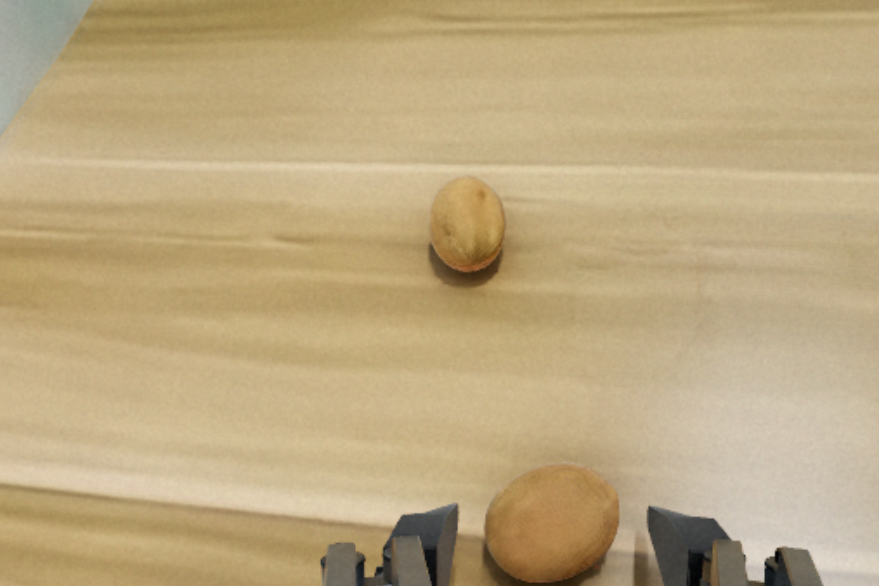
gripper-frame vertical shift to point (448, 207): 10 centimetres up
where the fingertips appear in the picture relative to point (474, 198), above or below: below
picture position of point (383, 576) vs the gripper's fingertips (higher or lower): lower
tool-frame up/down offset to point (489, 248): 8 centimetres up
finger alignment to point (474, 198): 3 centimetres left, then 10 centimetres up
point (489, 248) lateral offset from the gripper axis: 2 centimetres left
